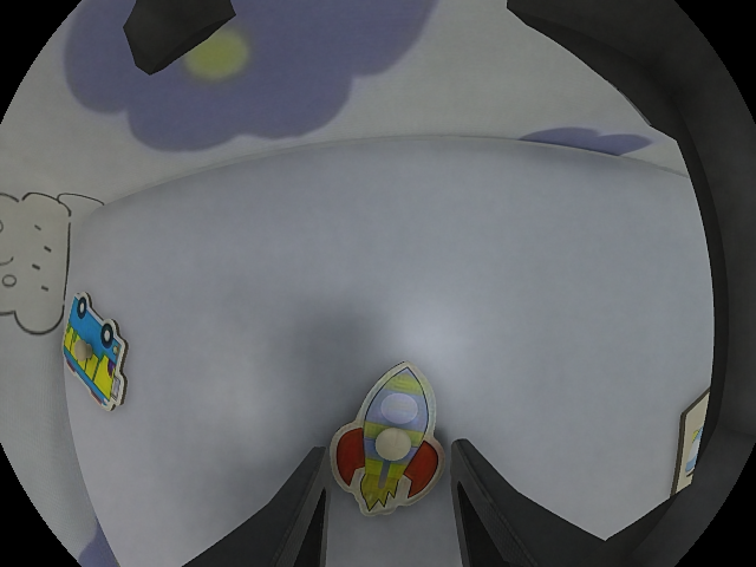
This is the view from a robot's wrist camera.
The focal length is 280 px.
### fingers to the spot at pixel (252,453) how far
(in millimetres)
About 62 millimetres

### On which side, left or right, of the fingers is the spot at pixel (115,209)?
Left

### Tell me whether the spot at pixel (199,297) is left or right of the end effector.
Left

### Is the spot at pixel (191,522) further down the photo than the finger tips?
Yes

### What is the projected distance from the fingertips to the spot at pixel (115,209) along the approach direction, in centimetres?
About 7.5 centimetres

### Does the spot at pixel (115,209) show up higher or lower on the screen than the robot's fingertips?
Higher

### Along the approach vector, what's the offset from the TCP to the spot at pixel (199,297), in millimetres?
About 45 millimetres

